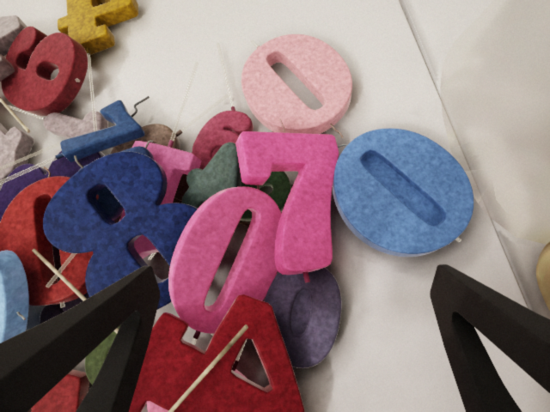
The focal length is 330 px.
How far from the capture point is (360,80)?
0.21 metres

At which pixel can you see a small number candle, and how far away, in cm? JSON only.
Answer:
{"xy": [59, 126], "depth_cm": 22.1}

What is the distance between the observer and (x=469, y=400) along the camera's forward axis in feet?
0.29

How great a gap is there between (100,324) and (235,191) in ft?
0.29

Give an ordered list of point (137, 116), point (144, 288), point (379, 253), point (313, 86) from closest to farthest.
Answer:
point (144, 288) → point (379, 253) → point (313, 86) → point (137, 116)

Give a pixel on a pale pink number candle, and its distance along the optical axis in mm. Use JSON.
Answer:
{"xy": [257, 87], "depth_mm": 205}

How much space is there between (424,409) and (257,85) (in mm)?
197

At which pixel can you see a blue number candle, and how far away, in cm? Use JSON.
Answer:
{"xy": [391, 188], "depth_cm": 17.5}

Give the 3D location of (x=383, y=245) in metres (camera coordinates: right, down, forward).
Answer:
(0.054, 0.019, 0.162)

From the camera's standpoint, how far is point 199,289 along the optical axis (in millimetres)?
152

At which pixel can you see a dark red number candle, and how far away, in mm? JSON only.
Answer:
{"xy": [28, 74], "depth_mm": 229}

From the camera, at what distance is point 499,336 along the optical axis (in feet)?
0.25

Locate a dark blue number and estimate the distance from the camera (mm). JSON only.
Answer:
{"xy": [81, 226], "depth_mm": 159}

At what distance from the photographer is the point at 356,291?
17.0 cm

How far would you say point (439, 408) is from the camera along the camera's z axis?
14.9 cm

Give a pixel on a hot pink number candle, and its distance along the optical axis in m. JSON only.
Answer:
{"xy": [192, 291], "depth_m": 0.151}

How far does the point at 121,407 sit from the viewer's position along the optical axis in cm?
9.2

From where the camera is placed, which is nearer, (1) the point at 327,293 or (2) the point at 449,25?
(1) the point at 327,293

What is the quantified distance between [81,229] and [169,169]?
53 mm

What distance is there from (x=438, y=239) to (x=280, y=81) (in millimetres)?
130

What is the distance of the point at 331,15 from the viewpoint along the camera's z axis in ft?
0.75

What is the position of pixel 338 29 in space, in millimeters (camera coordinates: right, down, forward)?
(44, -122, 224)

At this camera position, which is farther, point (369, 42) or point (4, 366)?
point (369, 42)
